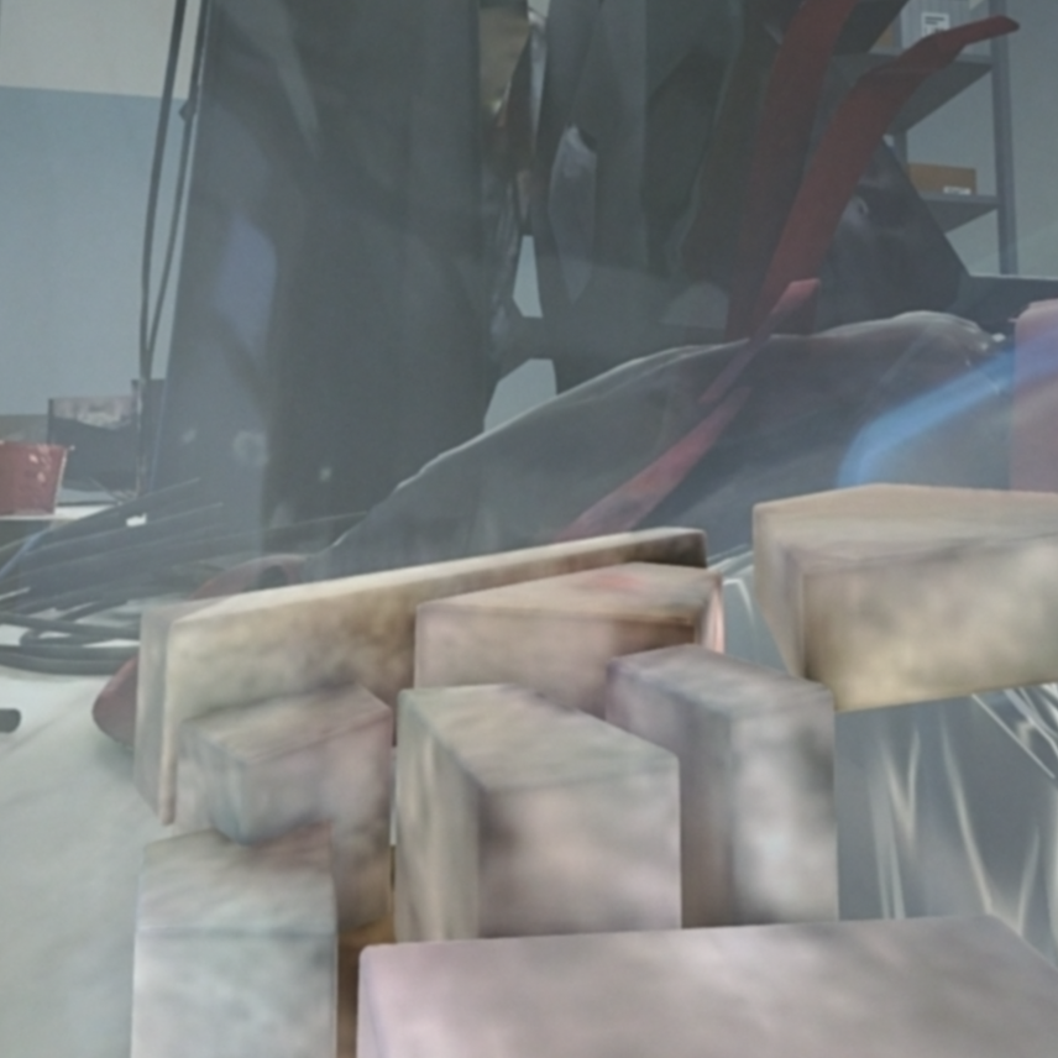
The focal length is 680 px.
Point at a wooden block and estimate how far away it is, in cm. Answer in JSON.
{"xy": [249, 758], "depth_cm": 8.4}
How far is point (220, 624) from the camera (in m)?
0.101
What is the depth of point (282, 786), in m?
0.086
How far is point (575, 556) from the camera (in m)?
0.129
